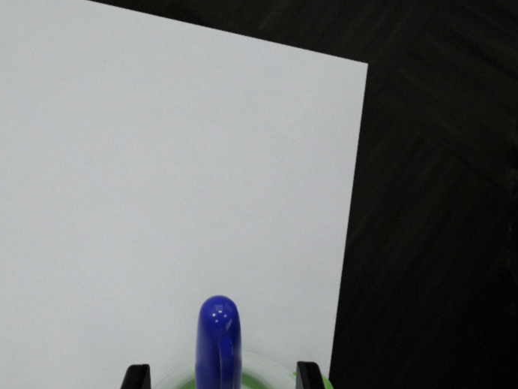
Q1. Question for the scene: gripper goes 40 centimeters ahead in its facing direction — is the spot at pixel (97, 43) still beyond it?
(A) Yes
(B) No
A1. B

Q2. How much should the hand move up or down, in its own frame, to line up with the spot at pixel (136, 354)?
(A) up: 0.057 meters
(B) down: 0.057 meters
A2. B

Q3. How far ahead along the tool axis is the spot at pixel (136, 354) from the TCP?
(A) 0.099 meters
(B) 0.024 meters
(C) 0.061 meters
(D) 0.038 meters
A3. A

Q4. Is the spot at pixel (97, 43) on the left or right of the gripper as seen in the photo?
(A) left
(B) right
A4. A

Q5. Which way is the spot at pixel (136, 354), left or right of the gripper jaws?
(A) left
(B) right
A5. A

